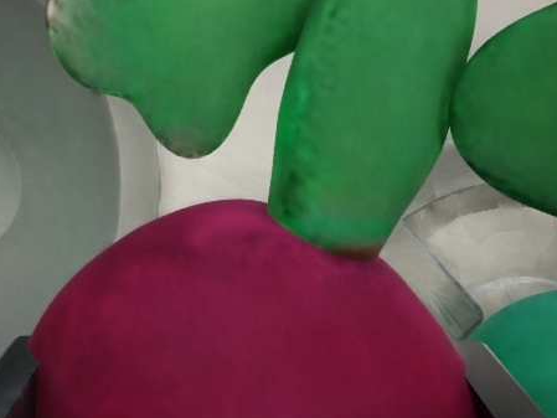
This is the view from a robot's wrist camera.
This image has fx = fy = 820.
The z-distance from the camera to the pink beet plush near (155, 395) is 8.7 centimetres.
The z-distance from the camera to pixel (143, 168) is 21.9 centimetres.
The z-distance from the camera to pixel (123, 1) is 10.1 centimetres.
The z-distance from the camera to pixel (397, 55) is 9.4 centimetres.
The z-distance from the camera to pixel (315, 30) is 9.8 centimetres.
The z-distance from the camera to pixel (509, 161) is 9.8 centimetres.
